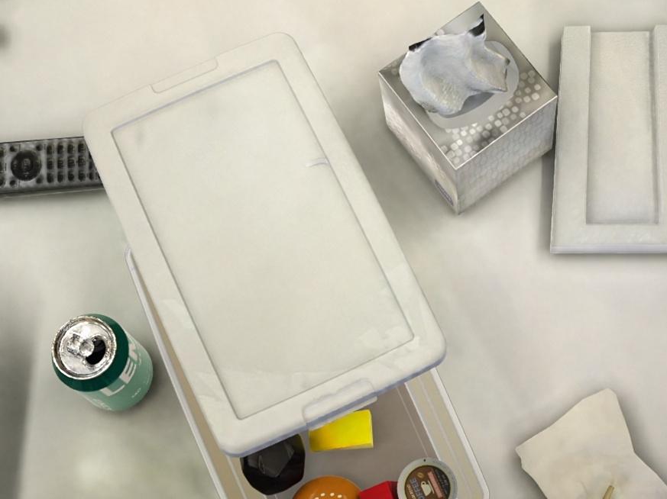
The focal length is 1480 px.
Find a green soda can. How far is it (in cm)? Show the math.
Position in the image: (125, 375)
Edges: (74, 390), (129, 333)
Size in pixels = √((129 − 74)² + (390 − 333)²) = 79 px
Real size ≈ 6.5 cm
Depth = focal length × real size ÷ size in pixels = 1480 × 6.5 ÷ 79 = 121.8 cm
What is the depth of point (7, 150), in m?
1.378
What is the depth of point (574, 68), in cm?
136.6
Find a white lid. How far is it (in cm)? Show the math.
Position in the image: (300, 295)
Edges: (149, 294), (373, 191)
Size in pixels = √((373 − 149)² + (294 − 191)²) = 247 px
Real size ≈ 20.5 cm
Depth = focal length × real size ÷ size in pixels = 1480 × 20.5 ÷ 247 = 122.8 cm
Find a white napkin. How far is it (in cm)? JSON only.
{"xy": [597, 429], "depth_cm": 126.6}
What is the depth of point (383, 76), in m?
1.264
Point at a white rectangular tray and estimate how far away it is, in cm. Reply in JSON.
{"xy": [623, 160], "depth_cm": 135.3}
